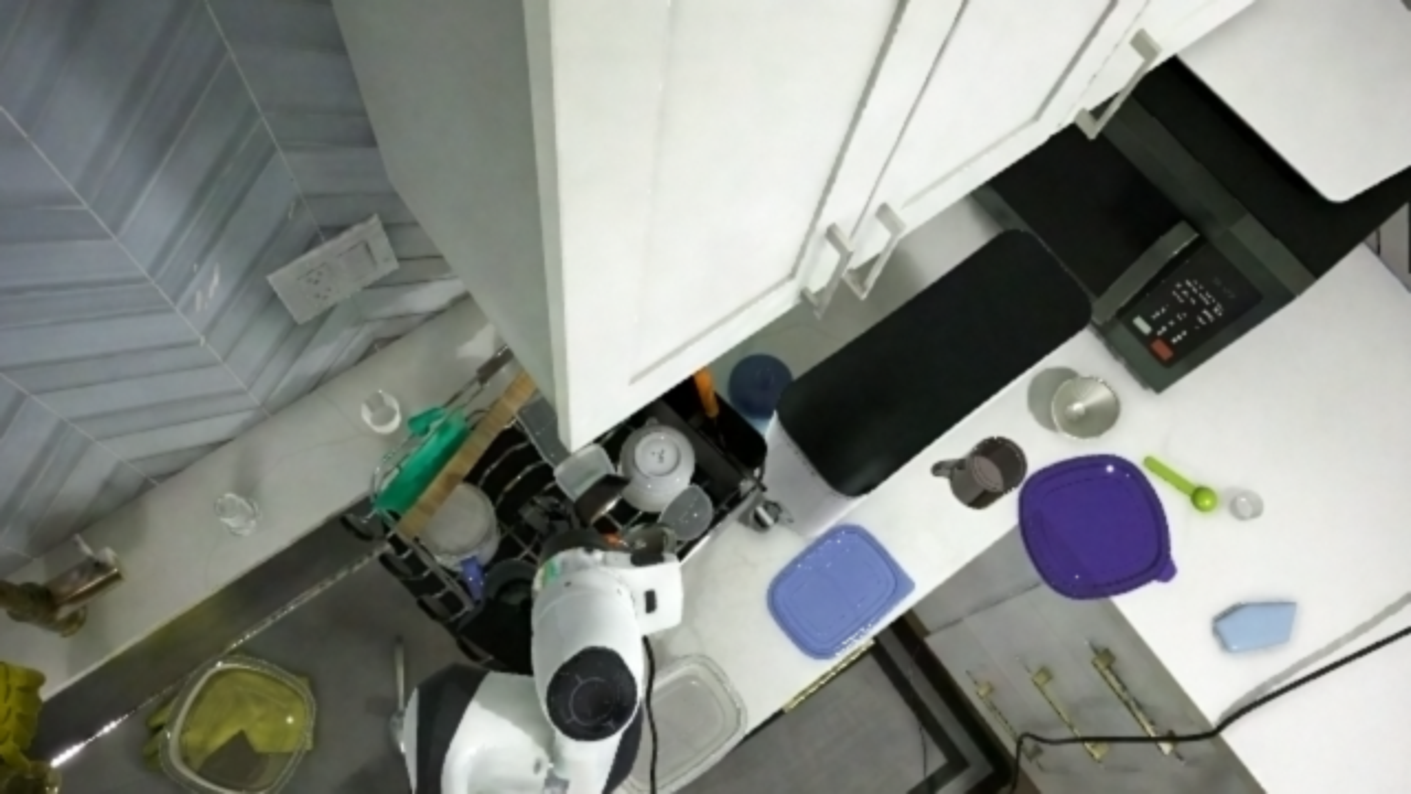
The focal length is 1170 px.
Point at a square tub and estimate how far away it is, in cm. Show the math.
Position in the image: (237, 733)
Edge pixels: (172, 707), (305, 752)
Span in pixels = √((305 - 172)² + (752 - 707)²) = 140 px
True span ≈ 17.3 cm
Depth = focal length × true span / span in pixels = 1170 × 17.3 / 140 = 144.6 cm
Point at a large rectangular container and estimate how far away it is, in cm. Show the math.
Position in the image: (907, 365)
Edge pixels: (895, 309), (973, 412)
Span in pixels = √((973 - 895)² + (412 - 309)²) = 129 px
True span ≈ 13.5 cm
Depth = focal length × true span / span in pixels = 1170 × 13.5 / 129 = 122.4 cm
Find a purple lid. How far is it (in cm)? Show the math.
Position in the image: (1092, 545)
Edge pixels: (1076, 456), (1111, 596)
Span in pixels = √((1111 - 1076)² + (596 - 456)²) = 144 px
True span ≈ 17.7 cm
Depth = focal length × true span / span in pixels = 1170 × 17.7 / 144 = 143.8 cm
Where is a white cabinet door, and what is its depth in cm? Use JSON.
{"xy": [944, 151], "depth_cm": 100.2}
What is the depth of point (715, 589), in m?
1.392
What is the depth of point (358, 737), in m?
1.525
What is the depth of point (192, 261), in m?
1.044
